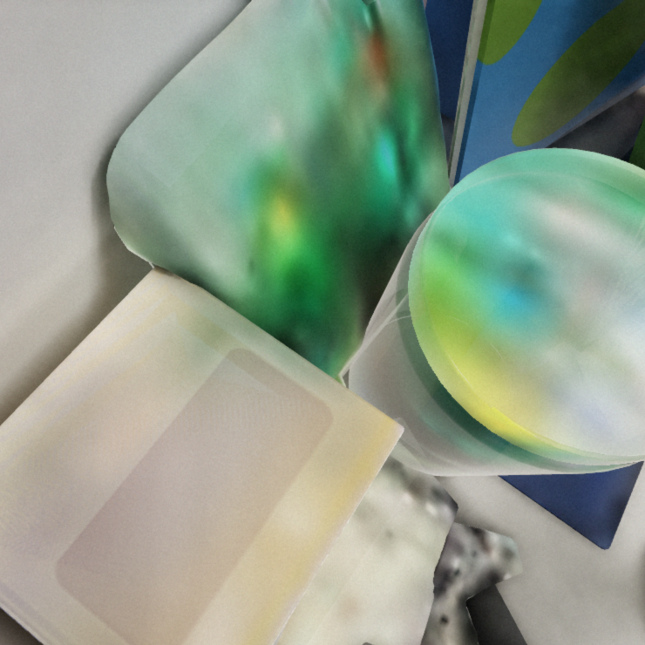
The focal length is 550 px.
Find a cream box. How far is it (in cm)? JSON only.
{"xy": [227, 506], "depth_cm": 13.8}
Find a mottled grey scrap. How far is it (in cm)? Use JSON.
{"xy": [478, 557], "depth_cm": 22.7}
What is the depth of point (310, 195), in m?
0.178
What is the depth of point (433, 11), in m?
0.258
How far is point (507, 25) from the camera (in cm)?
18.8
